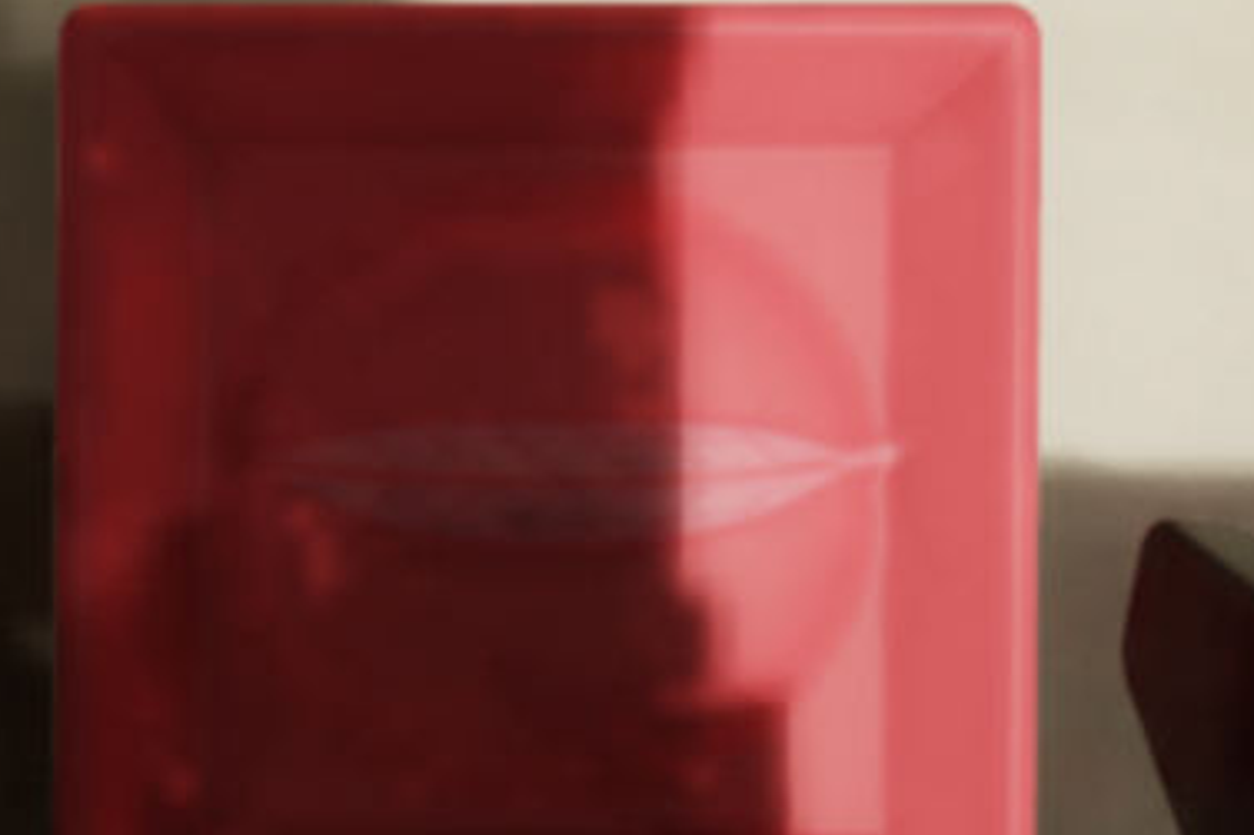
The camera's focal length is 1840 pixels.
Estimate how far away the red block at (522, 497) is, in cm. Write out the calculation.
Physical size ≈ 5.3 cm
Edges: (53, 497), (1036, 497)
Size in pixels = 1036 - 53 = 983 px
Depth = focal length × physical size / size in pixels = 1840 × 5.3 / 983 = 9.9 cm
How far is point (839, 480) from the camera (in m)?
0.101
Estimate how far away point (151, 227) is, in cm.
10.1
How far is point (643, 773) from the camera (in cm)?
10.2
